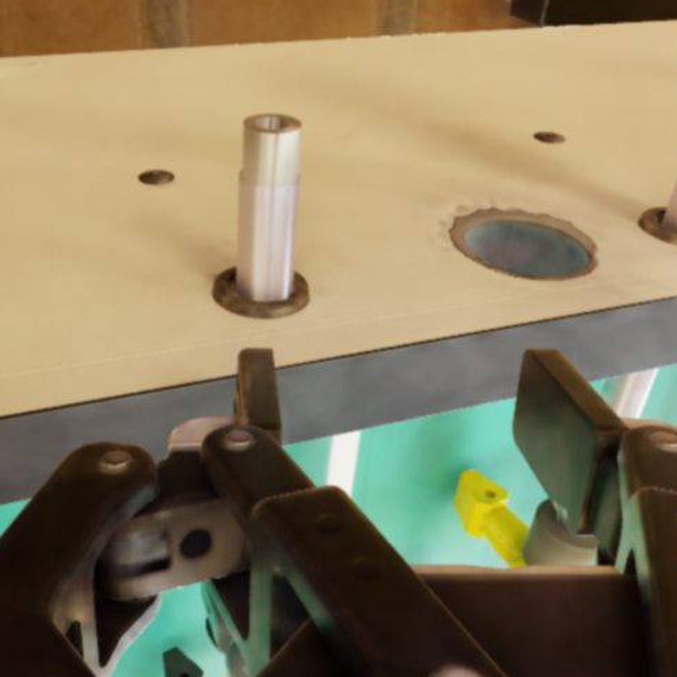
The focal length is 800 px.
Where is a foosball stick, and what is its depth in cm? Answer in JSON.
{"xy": [266, 177], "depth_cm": 19.6}
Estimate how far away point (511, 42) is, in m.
0.469
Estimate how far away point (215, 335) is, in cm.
20.7
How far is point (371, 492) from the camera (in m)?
0.410
